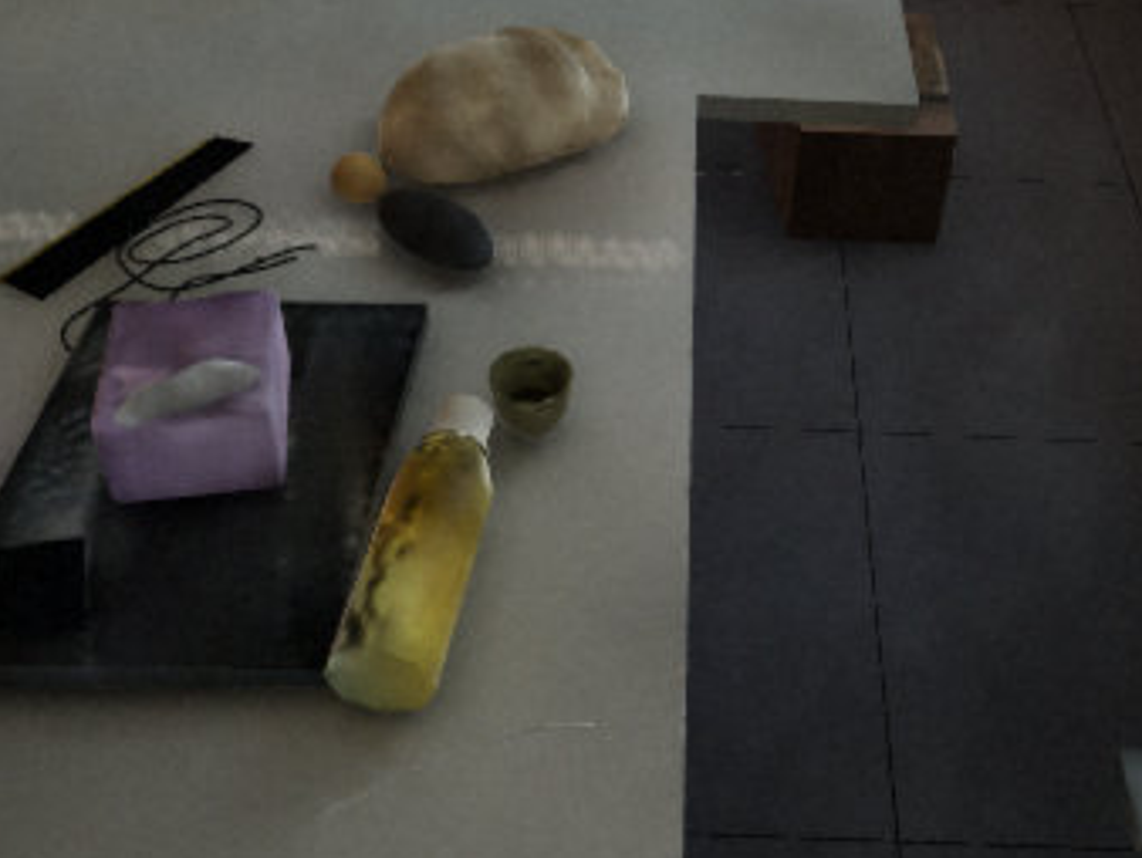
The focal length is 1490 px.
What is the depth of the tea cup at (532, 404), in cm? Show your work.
Real size ≈ 6.1 cm
Opposite edges: (532, 348), (532, 438)
Size in the image = 438 − 348 = 90 px
Distance from the camera = focal length × real size / size in the image = 1490 × 6.1 / 90 = 101.0 cm
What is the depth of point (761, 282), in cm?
225.4
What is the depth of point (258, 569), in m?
0.857
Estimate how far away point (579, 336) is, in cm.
104.8
